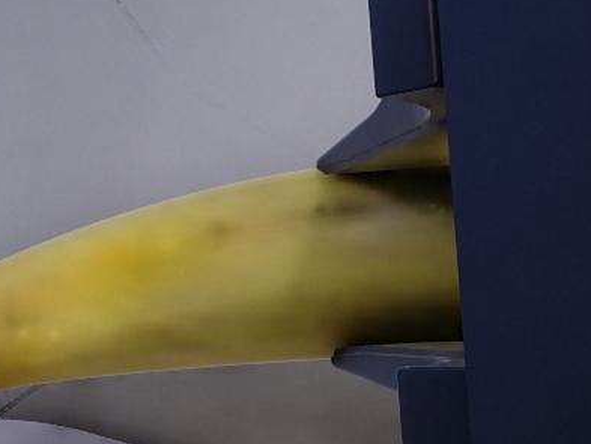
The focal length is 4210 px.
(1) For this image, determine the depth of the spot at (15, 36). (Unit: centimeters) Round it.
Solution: 74
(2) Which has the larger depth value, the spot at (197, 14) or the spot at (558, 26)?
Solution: spot at (197, 14)
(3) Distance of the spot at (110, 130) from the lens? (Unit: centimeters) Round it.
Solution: 74
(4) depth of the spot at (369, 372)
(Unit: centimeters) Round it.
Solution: 65
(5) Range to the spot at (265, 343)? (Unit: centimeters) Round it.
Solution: 67
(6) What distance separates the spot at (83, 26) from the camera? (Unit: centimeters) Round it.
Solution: 74
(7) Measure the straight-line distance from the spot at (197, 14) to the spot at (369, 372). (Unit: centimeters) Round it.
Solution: 11
